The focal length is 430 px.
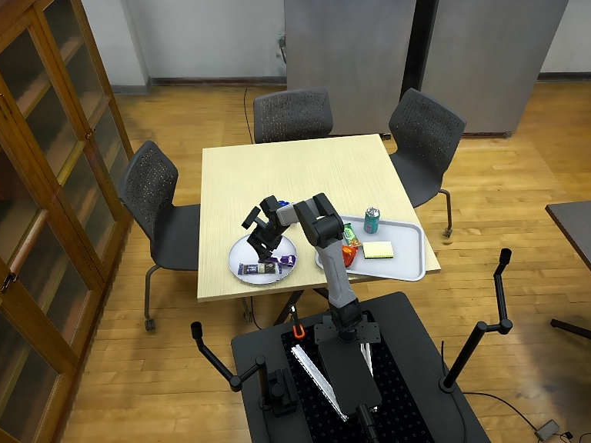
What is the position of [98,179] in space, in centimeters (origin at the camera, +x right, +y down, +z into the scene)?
(-102.2, -21.9, 226.8)

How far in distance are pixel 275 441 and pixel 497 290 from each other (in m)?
0.693

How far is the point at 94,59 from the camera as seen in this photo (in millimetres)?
2246

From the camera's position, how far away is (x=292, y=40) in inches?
110.43

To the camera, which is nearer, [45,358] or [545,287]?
[45,358]

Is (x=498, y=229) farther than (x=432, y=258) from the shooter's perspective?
Yes

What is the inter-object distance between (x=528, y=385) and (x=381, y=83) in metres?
2.100

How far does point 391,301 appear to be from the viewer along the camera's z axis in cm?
142.6

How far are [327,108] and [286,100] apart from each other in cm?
23.5

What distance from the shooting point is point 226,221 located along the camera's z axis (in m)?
1.805

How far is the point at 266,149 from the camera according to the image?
215.6 cm

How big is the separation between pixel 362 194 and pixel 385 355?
81.7 centimetres

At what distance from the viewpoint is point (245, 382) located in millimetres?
1242

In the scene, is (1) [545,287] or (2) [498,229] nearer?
(1) [545,287]

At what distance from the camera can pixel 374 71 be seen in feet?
9.700

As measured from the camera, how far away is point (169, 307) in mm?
2350

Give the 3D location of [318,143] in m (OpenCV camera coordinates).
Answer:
(0.117, -0.400, 2.185)
